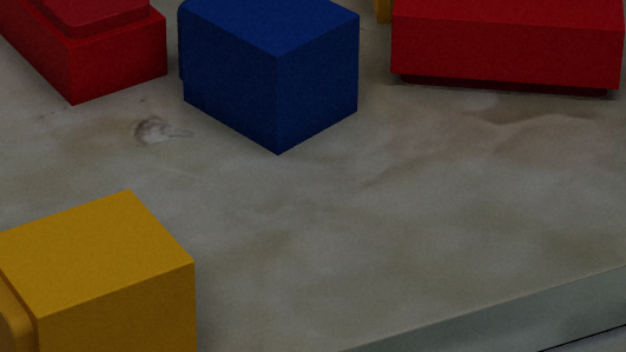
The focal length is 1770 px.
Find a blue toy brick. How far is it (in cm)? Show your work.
Pixel: (242, 26)
Edge pixels: (176, 15), (357, 103)
Span in pixels = √((357 - 176)² + (103 - 15)²) = 201 px
Real span ≈ 5.6 cm
Distance from the camera = focal length · real span / span in pixels = 1770 · 5.6 / 201 = 49.3 cm
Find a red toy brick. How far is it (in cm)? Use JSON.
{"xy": [519, 40], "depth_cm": 49.4}
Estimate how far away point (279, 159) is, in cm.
47.9
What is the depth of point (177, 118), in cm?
49.9
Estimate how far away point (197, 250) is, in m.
0.445
